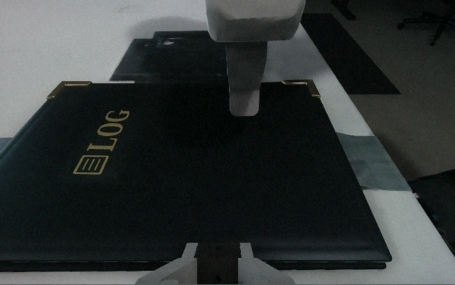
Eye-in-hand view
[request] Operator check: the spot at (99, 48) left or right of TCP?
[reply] left
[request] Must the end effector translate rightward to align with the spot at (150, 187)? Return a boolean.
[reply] False
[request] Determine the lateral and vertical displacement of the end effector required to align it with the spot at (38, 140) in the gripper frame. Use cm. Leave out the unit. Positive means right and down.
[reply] [-13, -6]
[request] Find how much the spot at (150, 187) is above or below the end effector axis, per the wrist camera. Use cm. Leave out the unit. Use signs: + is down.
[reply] -3
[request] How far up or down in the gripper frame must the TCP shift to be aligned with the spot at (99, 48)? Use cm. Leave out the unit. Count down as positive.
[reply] -17
